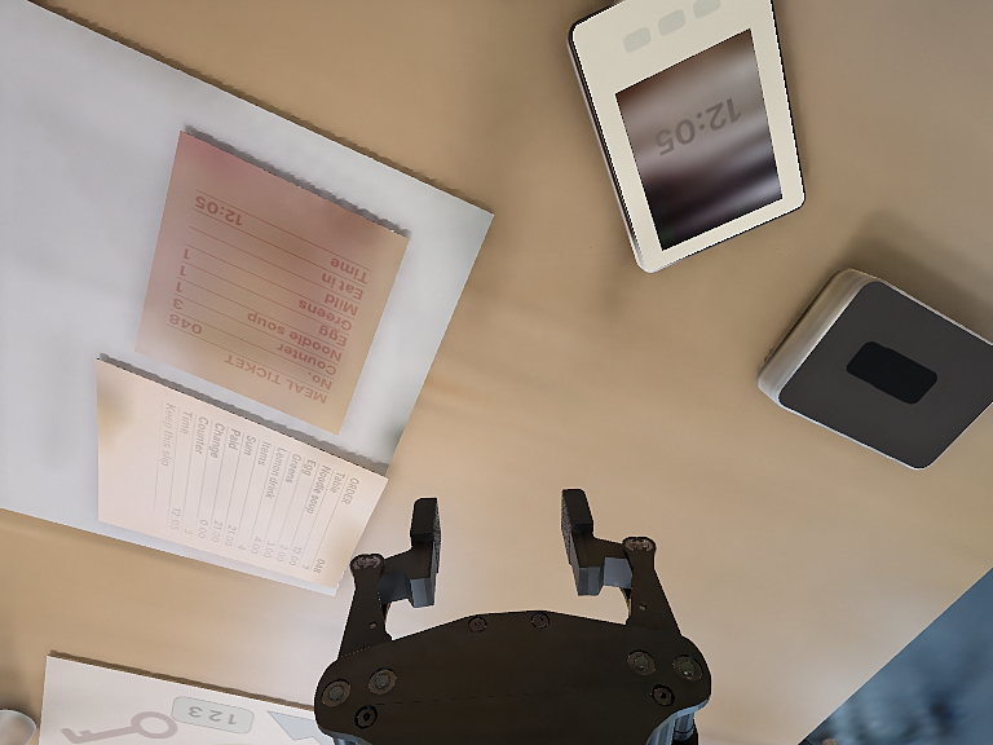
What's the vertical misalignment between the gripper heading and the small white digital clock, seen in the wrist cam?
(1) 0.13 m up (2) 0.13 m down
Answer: (1) 0.13 m up
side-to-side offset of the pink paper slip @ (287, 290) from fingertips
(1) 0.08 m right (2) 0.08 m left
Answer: (2) 0.08 m left
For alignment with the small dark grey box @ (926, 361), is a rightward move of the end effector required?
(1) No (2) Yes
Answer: (2) Yes
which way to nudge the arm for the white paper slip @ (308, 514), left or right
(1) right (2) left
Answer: (2) left
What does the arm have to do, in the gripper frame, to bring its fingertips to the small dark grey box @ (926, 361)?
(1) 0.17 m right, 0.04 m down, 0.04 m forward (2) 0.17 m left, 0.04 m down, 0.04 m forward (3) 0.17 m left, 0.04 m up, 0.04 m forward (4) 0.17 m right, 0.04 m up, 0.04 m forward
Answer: (4) 0.17 m right, 0.04 m up, 0.04 m forward
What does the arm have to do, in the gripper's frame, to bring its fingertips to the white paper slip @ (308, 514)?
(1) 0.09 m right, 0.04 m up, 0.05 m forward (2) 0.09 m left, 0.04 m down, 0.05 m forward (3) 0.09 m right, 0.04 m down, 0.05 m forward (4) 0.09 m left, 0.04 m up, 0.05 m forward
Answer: (2) 0.09 m left, 0.04 m down, 0.05 m forward
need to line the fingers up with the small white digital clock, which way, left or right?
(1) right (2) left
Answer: (1) right
